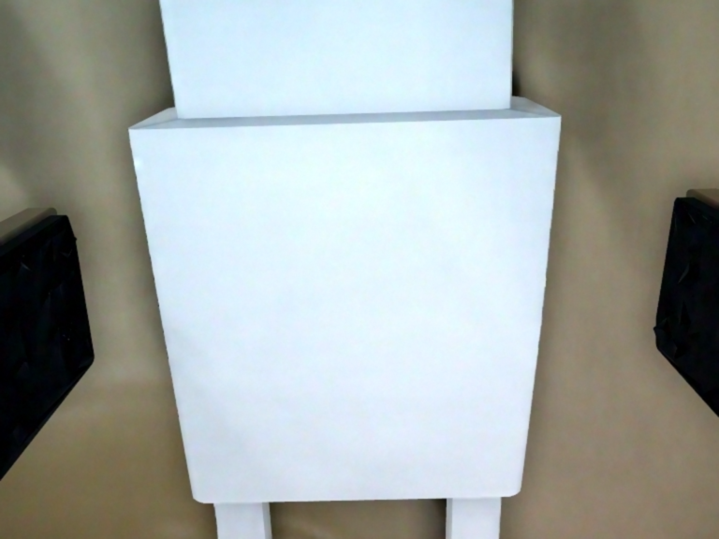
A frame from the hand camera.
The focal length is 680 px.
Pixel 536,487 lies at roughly 13 cm from the camera.
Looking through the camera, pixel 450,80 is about 8 cm away.
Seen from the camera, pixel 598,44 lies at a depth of 10 cm.
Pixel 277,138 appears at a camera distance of 8 cm.
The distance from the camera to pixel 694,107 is 10 cm.
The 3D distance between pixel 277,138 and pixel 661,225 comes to 7 cm.
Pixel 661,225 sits 11 cm from the camera.
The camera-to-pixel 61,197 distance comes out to 11 cm.
